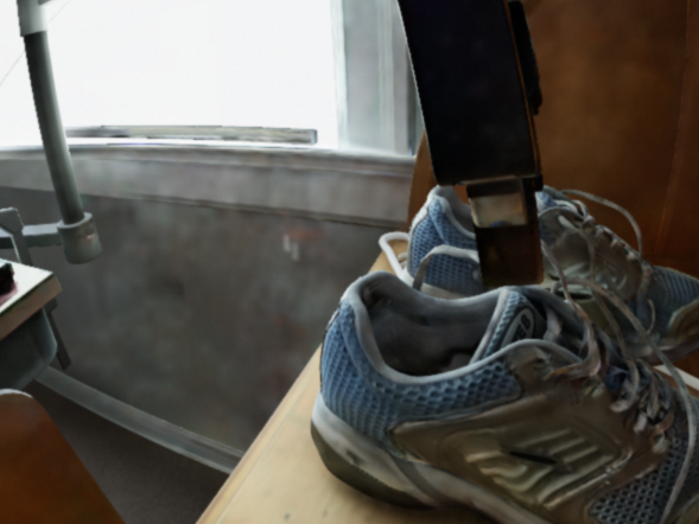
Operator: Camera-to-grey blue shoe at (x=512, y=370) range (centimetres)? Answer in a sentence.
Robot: I'd estimate 18.4cm.
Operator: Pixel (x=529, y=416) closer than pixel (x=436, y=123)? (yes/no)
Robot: No.
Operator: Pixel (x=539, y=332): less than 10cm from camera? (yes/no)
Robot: No.
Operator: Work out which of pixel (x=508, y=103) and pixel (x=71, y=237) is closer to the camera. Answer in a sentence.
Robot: The nearer one is pixel (x=508, y=103).
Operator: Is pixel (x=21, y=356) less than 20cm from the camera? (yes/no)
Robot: No.
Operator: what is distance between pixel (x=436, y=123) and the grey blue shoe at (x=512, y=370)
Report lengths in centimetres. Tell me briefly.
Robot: About 11.6cm apart.
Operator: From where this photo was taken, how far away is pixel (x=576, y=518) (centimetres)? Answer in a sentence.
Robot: I'd estimate 18.2cm.
